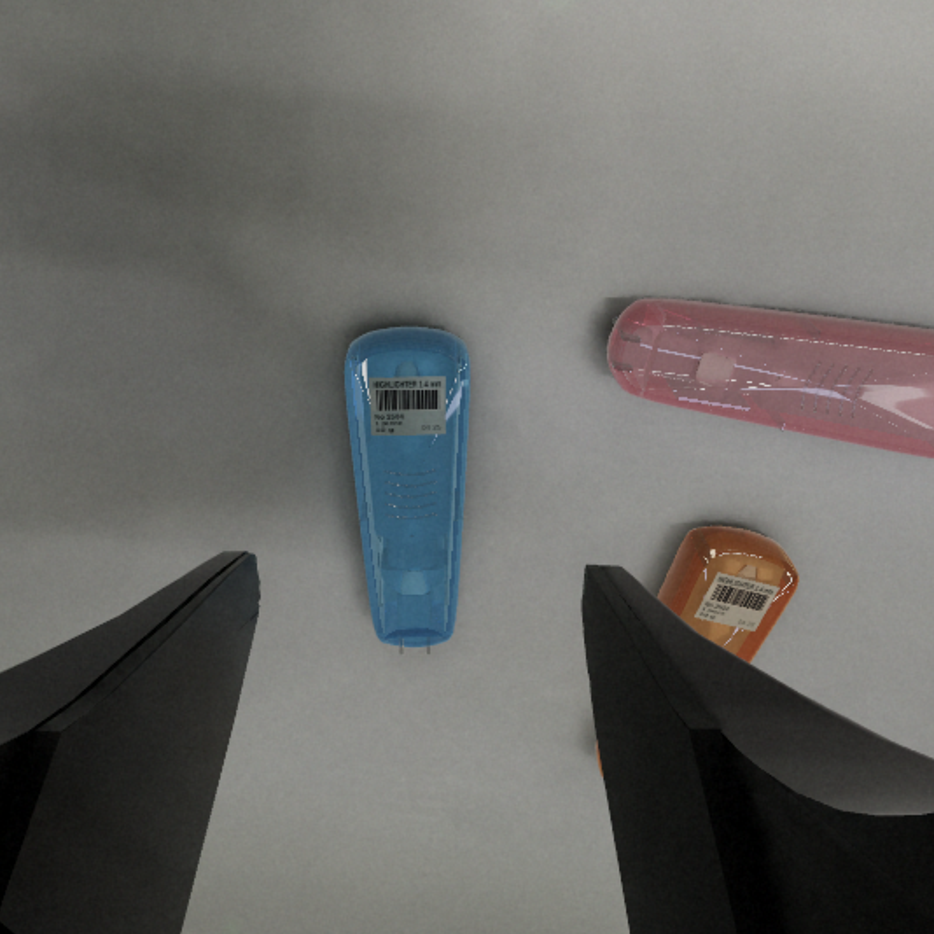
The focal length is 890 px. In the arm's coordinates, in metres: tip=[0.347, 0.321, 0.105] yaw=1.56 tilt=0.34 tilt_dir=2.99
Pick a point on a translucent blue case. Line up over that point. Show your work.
Translucent blue case: at (396, 515)
Spot straight below the gripper: (431, 386)
Gap right in the picture: about -0.009 m
Gap up in the picture: about -0.034 m
Picture right, in the arm's axes = (cos(yaw), sin(yaw)) = (cos(1.56), sin(1.56)) = (0.011, 1.000)
Picture up, in the arm's axes = (-sin(yaw), cos(yaw)) = (-1.000, 0.011)
Move = gap right * picture right + gap up * picture up = -0.009 * (0.011, 1.000) + (-0.034) * (-1.000, 0.011) = (0.034, -0.009) m
Goal = tip + move = (0.347, 0.321) + (0.034, -0.009) = (0.381, 0.312) m
Length of the move = sqrt(0.034^2 + (-0.009)^2) = 0.035 m
Already lined up (within 0.02 m)? 0.035 >= 0.02, so no
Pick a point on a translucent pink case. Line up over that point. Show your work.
Translucent pink case: at (812, 354)
Spot straight below the gripper: (431, 386)
Gap right in the picture: about 0.083 m
Gap up in the picture: about 0.006 m
Picture right, in the arm's axes = (cos(yaw), sin(yaw)) = (cos(1.56), sin(1.56)) = (0.011, 1.000)
Picture up, in the arm's axes = (-sin(yaw), cos(yaw)) = (-1.000, 0.011)
Move = gap right * picture right + gap up * picture up = 0.083 * (0.011, 1.000) + 0.006 * (-1.000, 0.011) = (-0.005, 0.083) m
Goal = tip + move = (0.347, 0.321) + (-0.005, 0.083) = (0.342, 0.404) m
Length of the move = sqrt((-0.005)^2 + 0.083^2) = 0.083 m
Already lined up (within 0.02 m)? 0.083 >= 0.02, so no
